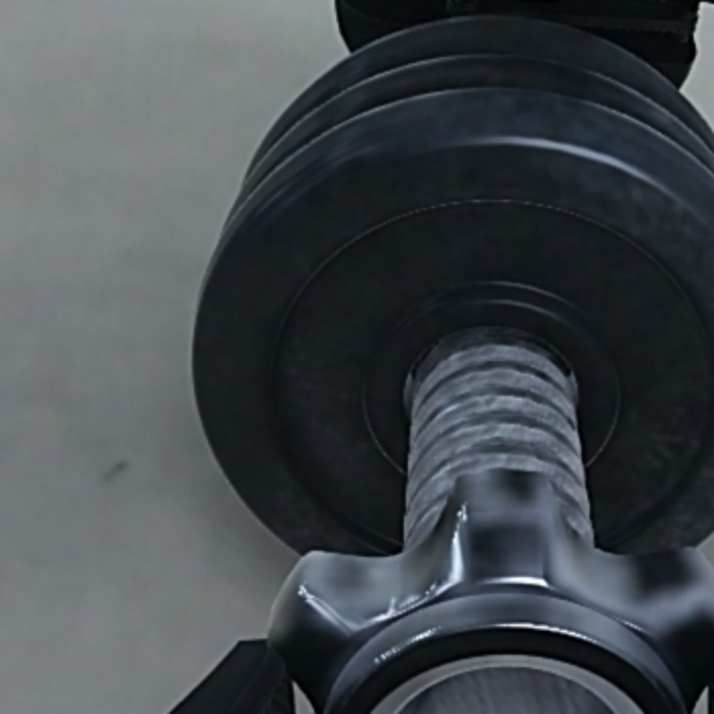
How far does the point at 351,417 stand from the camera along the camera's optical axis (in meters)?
0.177

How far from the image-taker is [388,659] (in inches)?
4.26

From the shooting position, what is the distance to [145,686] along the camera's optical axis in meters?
0.185

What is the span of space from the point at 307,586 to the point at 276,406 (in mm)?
63

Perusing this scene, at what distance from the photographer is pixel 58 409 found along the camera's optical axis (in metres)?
0.231

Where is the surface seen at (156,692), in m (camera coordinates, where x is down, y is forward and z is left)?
(0.053, 0.185, 0.032)

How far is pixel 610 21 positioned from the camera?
0.210m

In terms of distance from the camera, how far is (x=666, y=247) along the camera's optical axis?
15.3 centimetres

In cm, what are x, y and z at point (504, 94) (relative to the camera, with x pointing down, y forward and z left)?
(-3.6, 15.1, -2.0)

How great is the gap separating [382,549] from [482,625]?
0.084 m

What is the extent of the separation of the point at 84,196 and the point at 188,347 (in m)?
0.063

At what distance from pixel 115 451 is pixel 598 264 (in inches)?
4.27

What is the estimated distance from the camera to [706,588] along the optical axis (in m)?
0.112

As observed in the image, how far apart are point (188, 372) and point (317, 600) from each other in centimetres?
13.4

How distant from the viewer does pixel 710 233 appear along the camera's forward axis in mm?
152

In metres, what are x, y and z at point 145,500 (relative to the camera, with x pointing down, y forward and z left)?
(0.027, 0.215, 0.039)

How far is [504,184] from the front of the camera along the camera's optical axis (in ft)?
0.495
